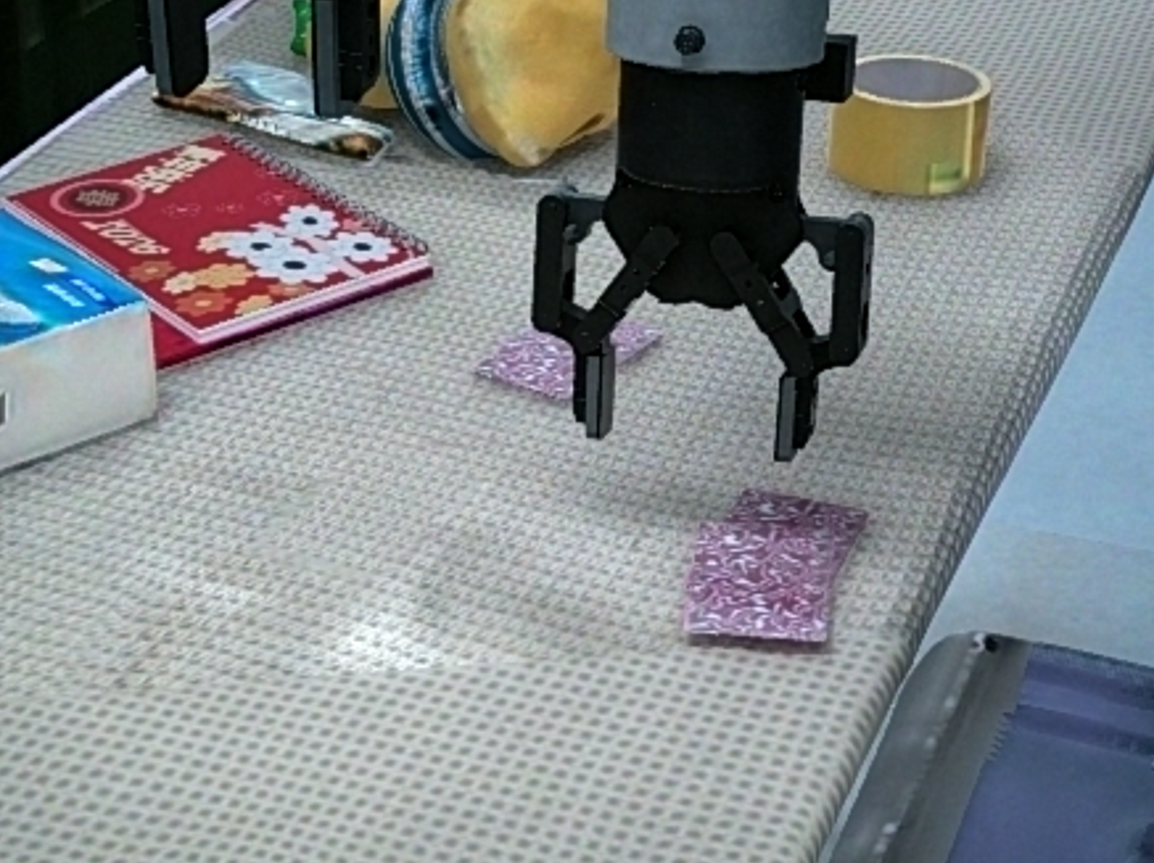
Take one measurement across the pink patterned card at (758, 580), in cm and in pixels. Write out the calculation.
Actual size ≈ 5.7 cm
Edges: (692, 576), (831, 586)
Size in pixels = √((831 - 692)² + (586 - 576)²) = 139 px
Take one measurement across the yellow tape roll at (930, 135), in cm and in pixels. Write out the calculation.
Actual size ≈ 8.6 cm
Edges: (830, 116), (987, 133)
Size in pixels = √((987 - 830)² + (133 - 116)²) = 158 px
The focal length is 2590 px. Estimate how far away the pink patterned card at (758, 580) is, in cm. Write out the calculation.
Distance from the camera = focal length × actual size / size in pixels = 2590 × 5.7 / 139 = 106.2 cm
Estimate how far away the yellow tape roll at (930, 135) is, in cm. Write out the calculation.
Distance from the camera = focal length × actual size / size in pixels = 2590 × 8.6 / 158 = 141.0 cm
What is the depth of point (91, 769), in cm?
96.5
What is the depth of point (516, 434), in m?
1.186
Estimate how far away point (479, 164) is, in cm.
145.8
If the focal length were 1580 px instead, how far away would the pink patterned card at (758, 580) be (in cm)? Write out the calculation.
Distance from the camera = focal length × actual size / size in pixels = 1580 × 5.7 / 139 = 64.8 cm
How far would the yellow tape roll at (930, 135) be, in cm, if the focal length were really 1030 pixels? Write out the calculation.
Distance from the camera = focal length × actual size / size in pixels = 1030 × 8.6 / 158 = 56.1 cm
